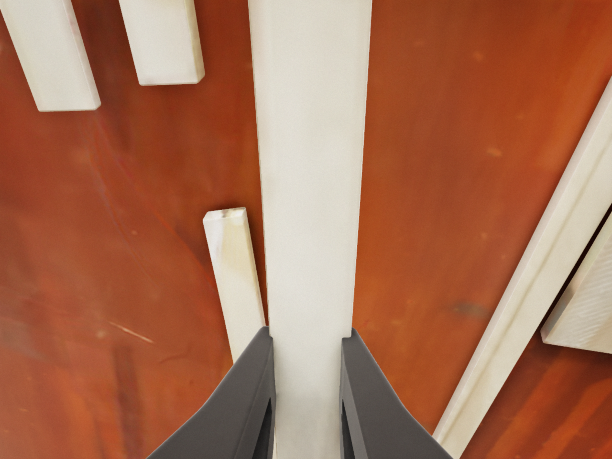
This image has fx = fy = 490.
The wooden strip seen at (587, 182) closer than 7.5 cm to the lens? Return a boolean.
False

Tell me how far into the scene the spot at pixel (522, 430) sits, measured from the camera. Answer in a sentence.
The distance between the lens and the spot at pixel (522, 430) is 21.4 cm.

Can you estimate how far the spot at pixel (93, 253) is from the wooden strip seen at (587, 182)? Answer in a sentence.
The direct distance between the wooden strip seen at (587, 182) and the spot at pixel (93, 253) works out to 17.5 cm.

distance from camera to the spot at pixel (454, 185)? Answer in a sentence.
The spot at pixel (454, 185) lies at roughly 15.4 cm from the camera.

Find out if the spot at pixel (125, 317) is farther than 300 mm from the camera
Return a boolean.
False

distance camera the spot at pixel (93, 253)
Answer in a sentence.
In camera coordinates, the spot at pixel (93, 253) has a depth of 19.2 cm.

